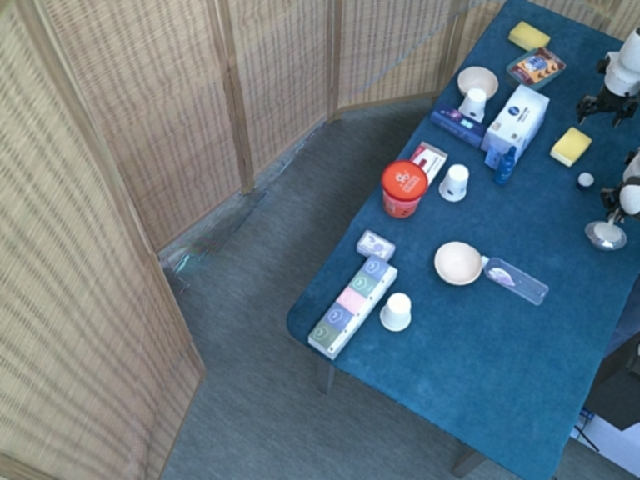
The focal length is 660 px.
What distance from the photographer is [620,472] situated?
2.201 m

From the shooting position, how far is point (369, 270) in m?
1.651

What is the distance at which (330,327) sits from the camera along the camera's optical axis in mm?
1577

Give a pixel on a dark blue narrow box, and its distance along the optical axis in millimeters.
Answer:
[467, 134], 1873 millimeters

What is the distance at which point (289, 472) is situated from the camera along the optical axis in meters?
2.183

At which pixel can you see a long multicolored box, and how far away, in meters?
(332, 336), 1.566 meters

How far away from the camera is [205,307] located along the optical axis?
2.454 m

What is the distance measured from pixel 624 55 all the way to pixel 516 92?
14.12 inches

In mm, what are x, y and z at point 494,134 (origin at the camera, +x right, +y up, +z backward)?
(480, 290, -1809)

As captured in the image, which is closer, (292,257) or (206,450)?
(206,450)

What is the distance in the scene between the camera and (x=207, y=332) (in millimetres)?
2408

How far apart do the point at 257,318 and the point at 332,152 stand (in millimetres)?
810

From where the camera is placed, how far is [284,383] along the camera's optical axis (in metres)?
2.324

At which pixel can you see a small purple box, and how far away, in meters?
(387,248), 1.698 meters

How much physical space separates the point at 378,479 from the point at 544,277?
0.927 m

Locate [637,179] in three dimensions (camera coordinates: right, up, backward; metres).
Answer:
(0.672, 0.128, -1.397)

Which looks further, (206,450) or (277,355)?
(277,355)

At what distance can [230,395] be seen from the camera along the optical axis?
2.301 metres

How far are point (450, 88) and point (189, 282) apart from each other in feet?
3.928

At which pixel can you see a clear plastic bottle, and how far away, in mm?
[493,266], 1652 mm

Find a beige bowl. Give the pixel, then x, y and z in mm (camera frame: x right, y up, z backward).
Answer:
(452, 259), at (343, -51, -1709)

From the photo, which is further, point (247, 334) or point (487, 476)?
point (247, 334)
